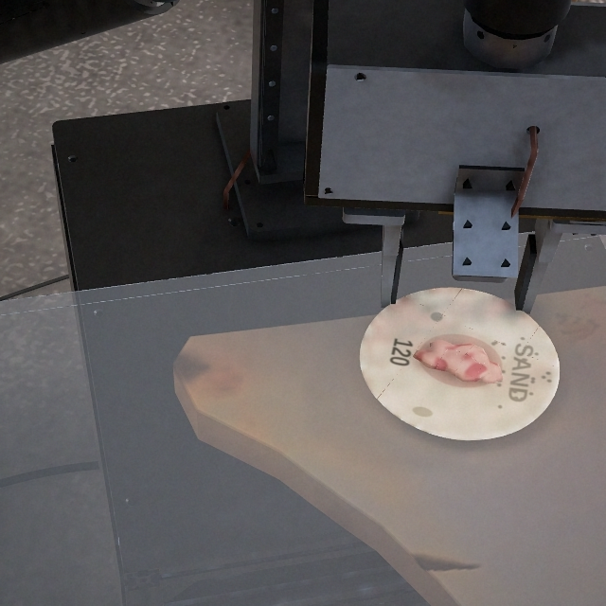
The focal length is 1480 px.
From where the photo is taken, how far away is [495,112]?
0.582m

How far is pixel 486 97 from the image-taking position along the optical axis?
57.6 centimetres

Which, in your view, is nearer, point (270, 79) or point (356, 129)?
point (356, 129)

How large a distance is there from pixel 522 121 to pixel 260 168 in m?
0.822

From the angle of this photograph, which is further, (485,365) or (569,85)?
(485,365)

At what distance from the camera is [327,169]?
2.009 feet

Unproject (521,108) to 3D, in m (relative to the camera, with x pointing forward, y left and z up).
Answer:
(0.580, -0.086, 0.076)

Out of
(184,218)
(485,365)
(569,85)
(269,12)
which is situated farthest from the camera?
(184,218)

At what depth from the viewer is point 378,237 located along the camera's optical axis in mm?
1419

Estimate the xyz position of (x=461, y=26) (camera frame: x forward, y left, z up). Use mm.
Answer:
(582, -62, 109)

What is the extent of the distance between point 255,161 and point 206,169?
84mm

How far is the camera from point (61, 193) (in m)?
1.475

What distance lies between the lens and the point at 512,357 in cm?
69.5

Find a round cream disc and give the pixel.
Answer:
(495,403)

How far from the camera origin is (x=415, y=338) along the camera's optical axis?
2.297 ft

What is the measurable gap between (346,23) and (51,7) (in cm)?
11.4

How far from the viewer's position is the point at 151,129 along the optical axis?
150.8 centimetres

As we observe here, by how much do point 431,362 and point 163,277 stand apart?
0.713 metres
